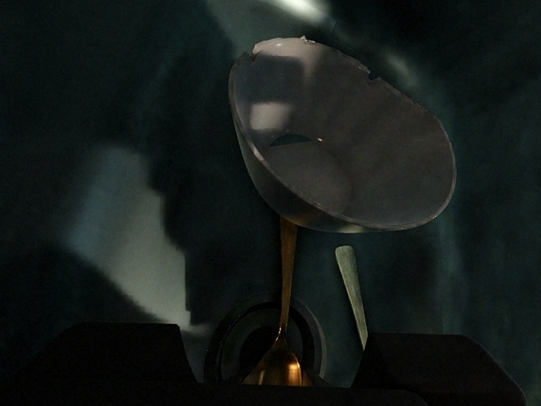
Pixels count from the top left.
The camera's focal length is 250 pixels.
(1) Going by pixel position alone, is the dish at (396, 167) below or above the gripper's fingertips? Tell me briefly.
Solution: The dish at (396, 167) appears above the gripper's fingertips in the image.
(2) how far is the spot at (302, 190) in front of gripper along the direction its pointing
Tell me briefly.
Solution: The spot at (302, 190): 10.4cm.
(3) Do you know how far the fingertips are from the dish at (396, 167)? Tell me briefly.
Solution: Around 17.2cm, I'd say.
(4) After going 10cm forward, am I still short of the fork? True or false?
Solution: false
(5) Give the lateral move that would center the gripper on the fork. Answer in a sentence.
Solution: That's 5.8cm to the right.
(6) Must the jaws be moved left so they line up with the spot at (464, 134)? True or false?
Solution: false
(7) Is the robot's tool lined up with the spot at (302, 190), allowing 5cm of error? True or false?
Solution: false
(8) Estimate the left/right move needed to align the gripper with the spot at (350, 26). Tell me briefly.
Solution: Maybe 7.4cm to the right.
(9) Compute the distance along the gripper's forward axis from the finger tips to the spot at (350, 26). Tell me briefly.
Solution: About 22.1cm, forward only.
